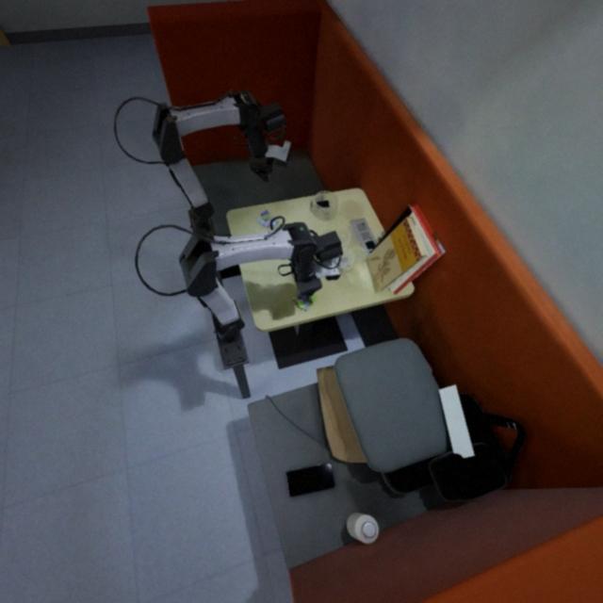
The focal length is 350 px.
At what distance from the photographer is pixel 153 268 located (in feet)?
6.930

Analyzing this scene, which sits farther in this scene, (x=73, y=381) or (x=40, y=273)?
(x=40, y=273)

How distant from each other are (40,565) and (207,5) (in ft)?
7.755

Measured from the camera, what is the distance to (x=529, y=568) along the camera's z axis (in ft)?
1.830

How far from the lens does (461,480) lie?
98.3 cm

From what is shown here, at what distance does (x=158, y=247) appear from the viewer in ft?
7.184

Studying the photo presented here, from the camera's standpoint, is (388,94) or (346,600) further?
(388,94)

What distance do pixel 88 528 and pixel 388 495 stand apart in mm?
1263

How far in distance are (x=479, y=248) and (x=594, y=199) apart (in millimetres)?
272

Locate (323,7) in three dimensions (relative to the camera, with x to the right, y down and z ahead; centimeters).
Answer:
(9.4, -124.8, 147.2)

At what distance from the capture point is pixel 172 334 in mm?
1914

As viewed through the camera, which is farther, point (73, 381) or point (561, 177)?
point (73, 381)

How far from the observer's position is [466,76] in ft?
3.022

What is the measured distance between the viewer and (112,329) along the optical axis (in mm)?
1904

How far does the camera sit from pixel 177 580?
140.1 cm

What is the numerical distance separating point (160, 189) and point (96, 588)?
219.3 centimetres

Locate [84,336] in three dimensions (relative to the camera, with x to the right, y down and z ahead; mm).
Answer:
(-1171, 190, 1872)
